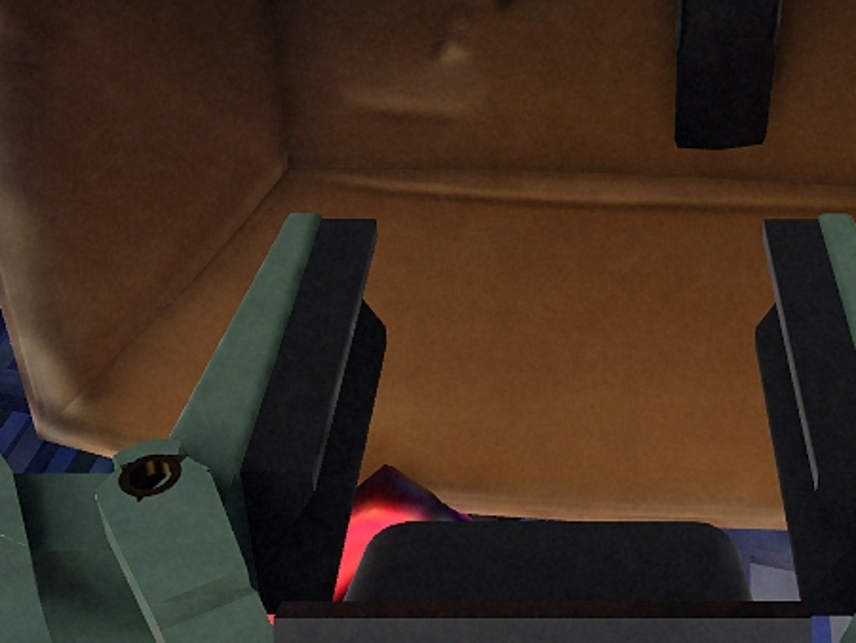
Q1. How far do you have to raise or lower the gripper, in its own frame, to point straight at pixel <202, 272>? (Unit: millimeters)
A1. The gripper should go 174 mm down.

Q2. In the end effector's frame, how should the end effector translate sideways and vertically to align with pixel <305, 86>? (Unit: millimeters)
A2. You'd move 115 mm to the left and 143 mm down.

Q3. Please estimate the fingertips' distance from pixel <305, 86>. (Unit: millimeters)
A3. Distance is 388 mm.

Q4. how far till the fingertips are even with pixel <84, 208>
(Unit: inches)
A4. 7.7 in along the approach axis.

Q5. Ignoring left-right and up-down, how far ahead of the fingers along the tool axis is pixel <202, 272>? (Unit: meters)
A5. That'd be 0.250 m.

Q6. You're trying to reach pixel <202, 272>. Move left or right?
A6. Hmm, left.

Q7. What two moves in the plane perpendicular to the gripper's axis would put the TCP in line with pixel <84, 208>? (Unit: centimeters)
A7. The in-plane displacement from the gripper axis to pixel <84, 208> amounts to 15.4 cm to the left and 11.2 cm down.

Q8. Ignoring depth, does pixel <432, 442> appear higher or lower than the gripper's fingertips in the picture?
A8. Pixel <432, 442> is lower in the picture.

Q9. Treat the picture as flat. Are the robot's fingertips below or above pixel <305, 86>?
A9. The robot's fingertips appear below pixel <305, 86> in the picture.

